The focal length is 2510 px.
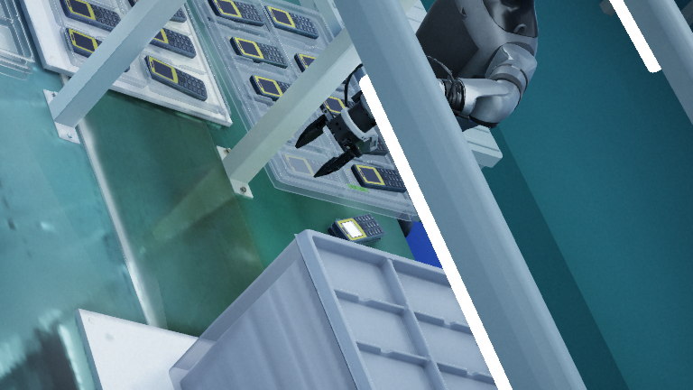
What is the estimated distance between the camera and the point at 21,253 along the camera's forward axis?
3.599m

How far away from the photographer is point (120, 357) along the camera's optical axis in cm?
356.3

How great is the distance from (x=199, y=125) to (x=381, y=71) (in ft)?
3.869

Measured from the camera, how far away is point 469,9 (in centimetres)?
446.8

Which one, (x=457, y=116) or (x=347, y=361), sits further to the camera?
(x=457, y=116)

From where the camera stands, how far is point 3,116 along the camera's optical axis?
3809mm

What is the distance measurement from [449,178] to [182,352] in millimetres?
859

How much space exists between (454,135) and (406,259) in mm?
612

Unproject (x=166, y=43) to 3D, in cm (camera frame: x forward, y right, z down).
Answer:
(423.7, -30.4, -25.5)

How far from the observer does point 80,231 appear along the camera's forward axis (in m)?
3.737

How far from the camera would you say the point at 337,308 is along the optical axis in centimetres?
339.1

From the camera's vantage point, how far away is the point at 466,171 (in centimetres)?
297.6

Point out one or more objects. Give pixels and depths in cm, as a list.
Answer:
- metal upright post (295, 101): 404.8 cm
- phone (361, 233): 423.9 cm
- white work board (38, 11): 406.1 cm

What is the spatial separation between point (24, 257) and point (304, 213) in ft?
2.408

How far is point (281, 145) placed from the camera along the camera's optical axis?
4108mm

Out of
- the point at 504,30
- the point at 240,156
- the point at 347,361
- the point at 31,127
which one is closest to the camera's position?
the point at 347,361

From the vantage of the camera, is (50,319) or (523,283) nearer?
(523,283)

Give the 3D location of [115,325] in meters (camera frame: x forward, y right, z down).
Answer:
(3.608, -0.332, 0.188)
